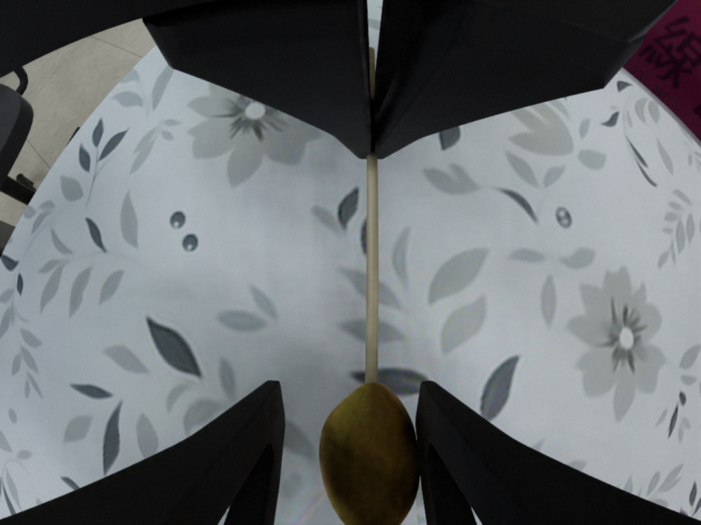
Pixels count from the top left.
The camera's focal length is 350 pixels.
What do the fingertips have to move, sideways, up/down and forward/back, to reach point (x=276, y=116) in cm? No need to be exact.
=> Left 4cm, up 7cm, forward 11cm
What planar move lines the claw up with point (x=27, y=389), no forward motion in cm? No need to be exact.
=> Left 19cm, down 6cm
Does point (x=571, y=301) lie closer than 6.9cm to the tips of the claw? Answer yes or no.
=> No
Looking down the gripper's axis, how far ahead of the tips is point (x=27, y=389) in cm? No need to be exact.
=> Approximately 3cm
